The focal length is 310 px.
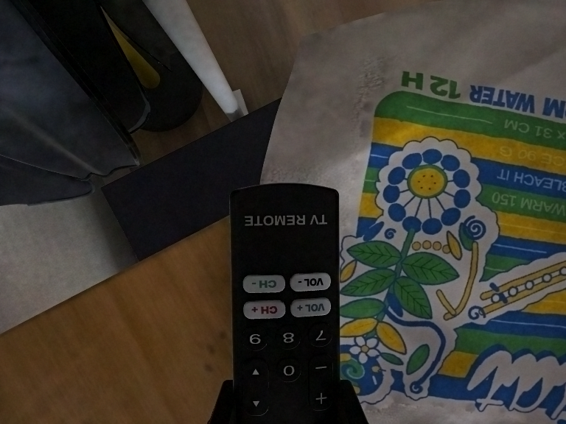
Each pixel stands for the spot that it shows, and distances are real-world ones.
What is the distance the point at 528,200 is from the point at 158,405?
229mm

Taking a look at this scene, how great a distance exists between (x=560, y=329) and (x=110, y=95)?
0.59 meters

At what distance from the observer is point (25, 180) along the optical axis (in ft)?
1.10

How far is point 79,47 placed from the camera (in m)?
0.42

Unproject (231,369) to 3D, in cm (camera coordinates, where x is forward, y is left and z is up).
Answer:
(17.3, 2.9, -8.7)

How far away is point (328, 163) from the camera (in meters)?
0.16

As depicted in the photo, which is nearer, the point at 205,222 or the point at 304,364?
the point at 304,364

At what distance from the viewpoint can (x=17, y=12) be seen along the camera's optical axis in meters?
0.14

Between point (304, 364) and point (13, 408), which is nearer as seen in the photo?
point (304, 364)

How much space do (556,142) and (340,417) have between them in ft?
0.57

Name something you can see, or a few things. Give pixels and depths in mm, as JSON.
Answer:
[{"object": "remote control", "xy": [293, 318], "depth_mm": 105}]

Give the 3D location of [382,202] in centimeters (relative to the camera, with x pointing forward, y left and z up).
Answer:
(16.6, -5.2, 0.5)

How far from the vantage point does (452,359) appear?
170 millimetres

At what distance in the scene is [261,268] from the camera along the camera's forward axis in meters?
0.10

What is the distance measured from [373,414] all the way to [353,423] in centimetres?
9.8

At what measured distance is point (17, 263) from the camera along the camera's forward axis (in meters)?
0.68

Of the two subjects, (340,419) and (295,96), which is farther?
(295,96)

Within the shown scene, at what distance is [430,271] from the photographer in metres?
0.17
